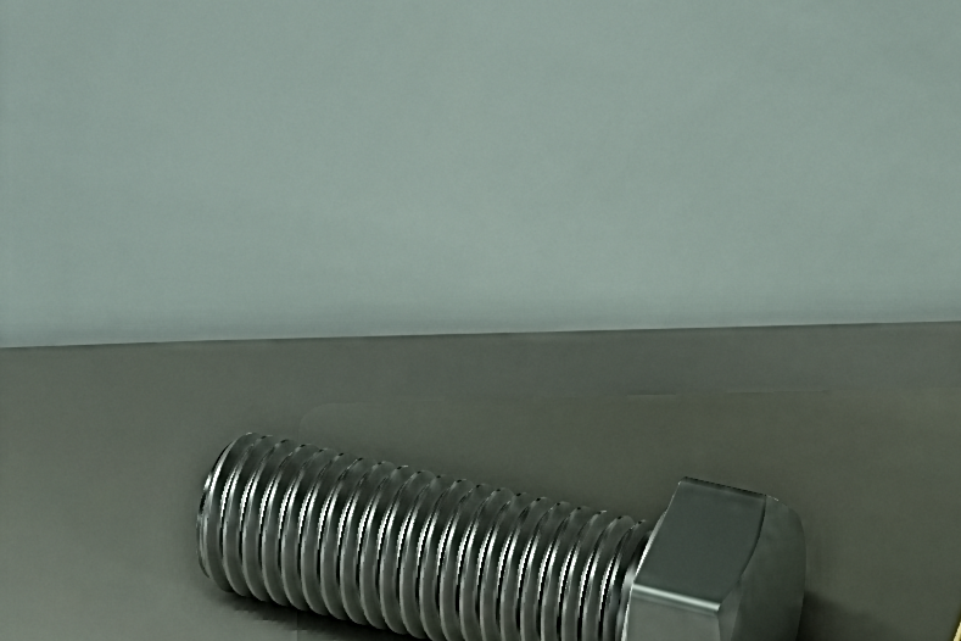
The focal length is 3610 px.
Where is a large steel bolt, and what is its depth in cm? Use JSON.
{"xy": [324, 550], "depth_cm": 41.5}
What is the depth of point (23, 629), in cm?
42.7
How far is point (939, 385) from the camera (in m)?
0.45
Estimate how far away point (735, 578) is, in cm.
39.6
